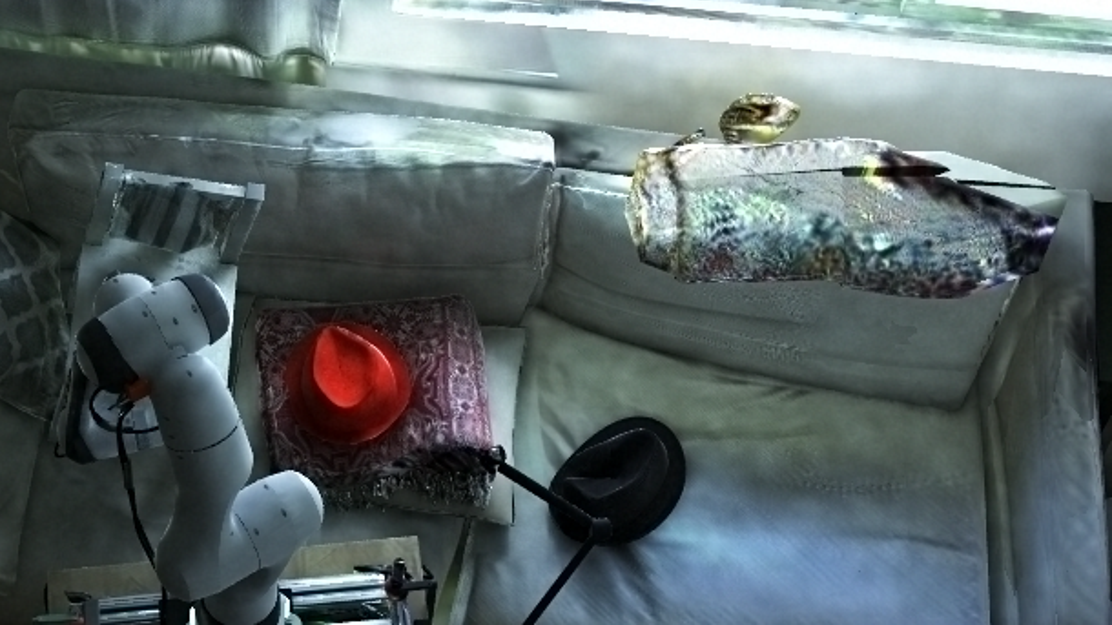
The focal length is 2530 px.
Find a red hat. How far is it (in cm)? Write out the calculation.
Pixel: (334, 383)
Edges: (330, 324), (362, 441)
Apparent size = √((362 − 330)² + (441 − 324)²) = 121 px
Actual size ≈ 20.8 cm
Depth = focal length × actual size / apparent size = 2530 × 20.8 / 121 = 434.9 cm
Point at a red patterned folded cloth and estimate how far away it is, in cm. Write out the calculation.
Pixel: (454, 379)
Edges: (260, 417), (488, 400)
Apparent size = √((488 − 260)² + (417 − 400)²) = 229 px
Actual size ≈ 39.5 cm
Depth = focal length × actual size / apparent size = 2530 × 39.5 / 229 = 436.4 cm
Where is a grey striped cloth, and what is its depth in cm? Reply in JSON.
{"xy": [166, 219], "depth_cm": 418.6}
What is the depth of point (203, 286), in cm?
348.1
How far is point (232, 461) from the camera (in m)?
3.461
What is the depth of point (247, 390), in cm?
444.2
